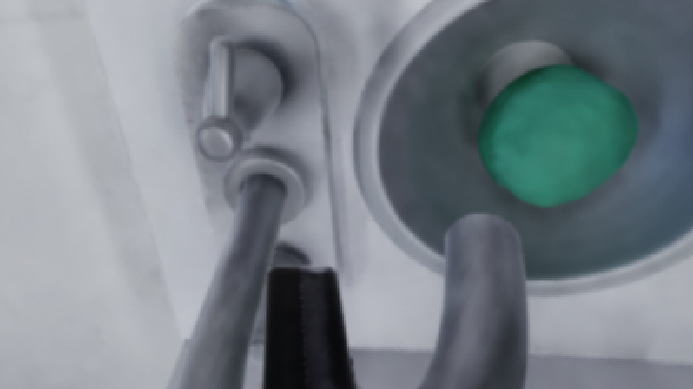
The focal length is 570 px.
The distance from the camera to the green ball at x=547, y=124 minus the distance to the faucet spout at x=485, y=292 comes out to one hundred fifteen millimetres.
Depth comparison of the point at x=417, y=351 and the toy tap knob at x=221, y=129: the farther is the point at x=417, y=351.
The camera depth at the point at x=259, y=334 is two hundred thirty-two millimetres.
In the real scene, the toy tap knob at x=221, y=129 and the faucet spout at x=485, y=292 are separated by ninety millimetres, point to point.
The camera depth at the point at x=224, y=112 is one hundred seventy-four millimetres.
